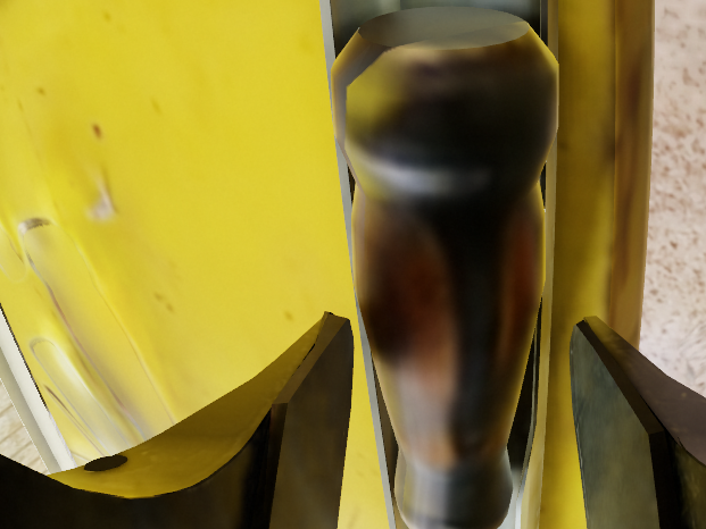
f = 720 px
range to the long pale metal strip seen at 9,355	385mm
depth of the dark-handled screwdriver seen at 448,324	125mm
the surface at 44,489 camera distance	41mm
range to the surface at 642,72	138mm
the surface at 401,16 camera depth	121mm
